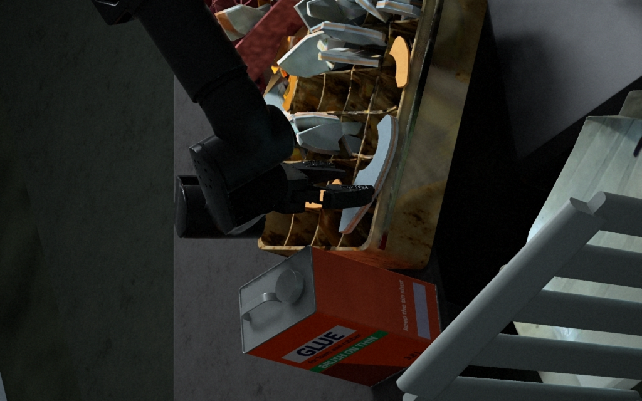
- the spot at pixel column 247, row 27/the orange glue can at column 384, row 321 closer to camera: orange glue can at column 384, row 321
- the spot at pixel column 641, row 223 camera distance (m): 2.37
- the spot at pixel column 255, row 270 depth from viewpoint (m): 3.60
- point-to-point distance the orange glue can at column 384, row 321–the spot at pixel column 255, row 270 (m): 0.54
